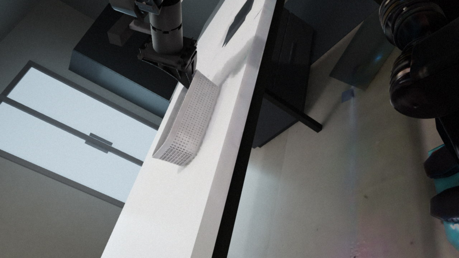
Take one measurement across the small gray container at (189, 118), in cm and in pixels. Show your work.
Actual span ≈ 18.0 cm
Edges: (170, 162), (208, 78)
Apparent span = √((208 − 170)² + (162 − 78)²) = 92 px
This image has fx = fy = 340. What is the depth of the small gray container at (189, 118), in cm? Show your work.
Distance = focal length × actual span / apparent span = 340 × 18.0 / 92 = 66.5 cm
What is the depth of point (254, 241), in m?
1.836
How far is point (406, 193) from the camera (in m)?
1.125
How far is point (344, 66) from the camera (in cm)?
188.8
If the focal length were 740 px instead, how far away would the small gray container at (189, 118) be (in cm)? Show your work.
Distance = focal length × actual span / apparent span = 740 × 18.0 / 92 = 144.8 cm
